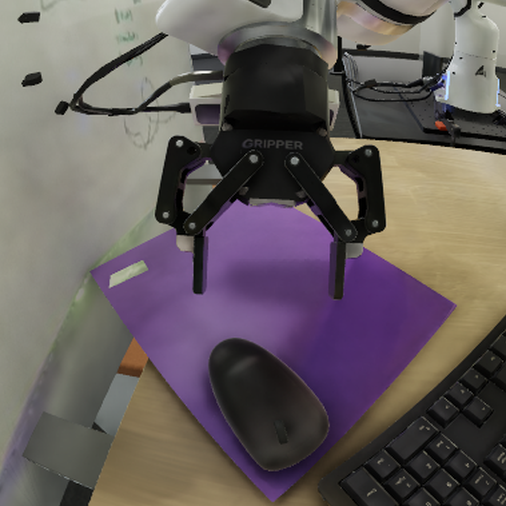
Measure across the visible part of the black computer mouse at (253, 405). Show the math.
True size ~ 5.8 cm
Edge pixels: (228, 424), (297, 375)
Apparent size = sqrt((297 - 228)**2 + (424 - 375)**2) = 85 px
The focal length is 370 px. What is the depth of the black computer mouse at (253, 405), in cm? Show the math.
Distance = focal length * true size / apparent size = 370 * 5.8 / 85 = 25.2 cm
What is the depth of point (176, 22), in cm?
18.7
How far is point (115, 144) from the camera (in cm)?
39.2
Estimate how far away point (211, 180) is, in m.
0.593
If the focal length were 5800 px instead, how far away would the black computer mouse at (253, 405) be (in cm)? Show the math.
Distance = focal length * true size / apparent size = 5800 * 5.8 / 85 = 395.8 cm
